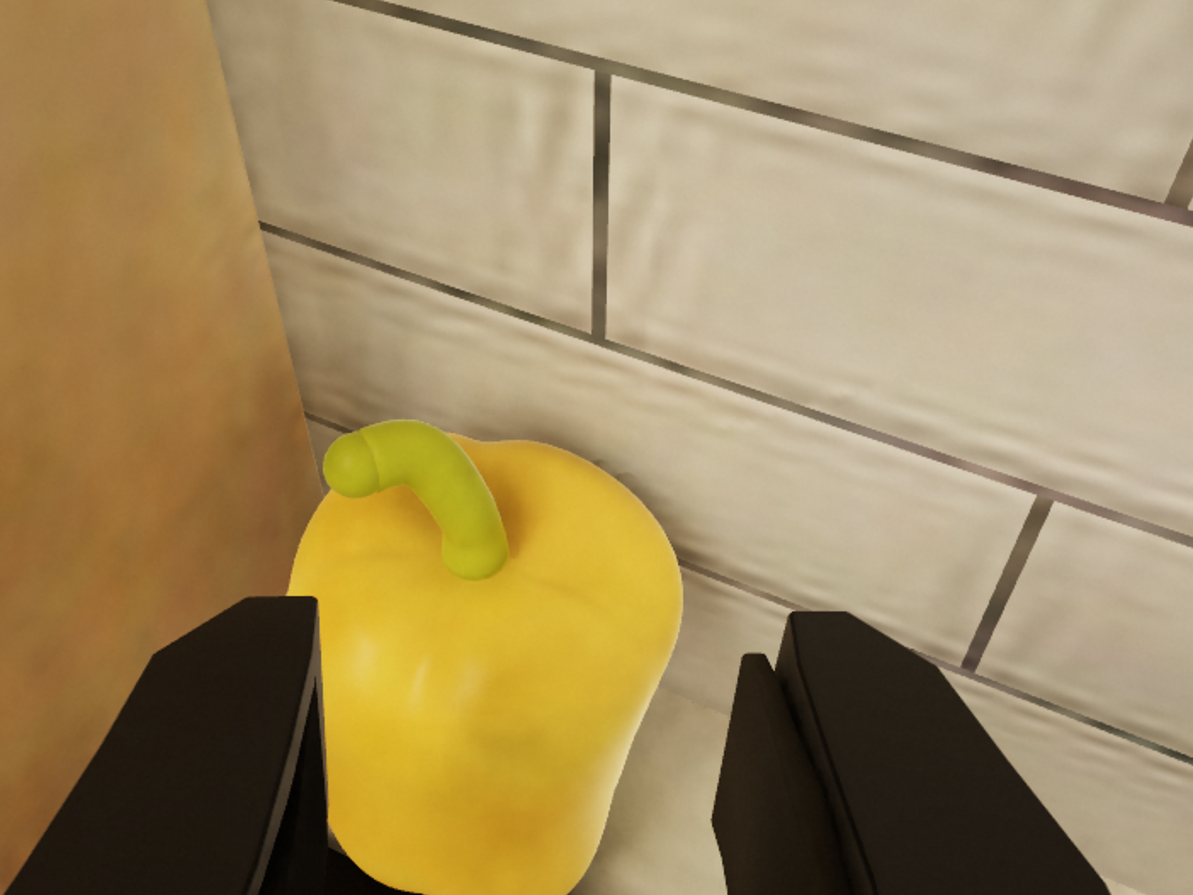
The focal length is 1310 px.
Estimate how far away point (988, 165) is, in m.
0.110
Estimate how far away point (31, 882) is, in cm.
7.5
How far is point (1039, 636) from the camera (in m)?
0.150
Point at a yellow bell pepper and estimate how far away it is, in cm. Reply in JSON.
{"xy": [527, 562], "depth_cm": 15.1}
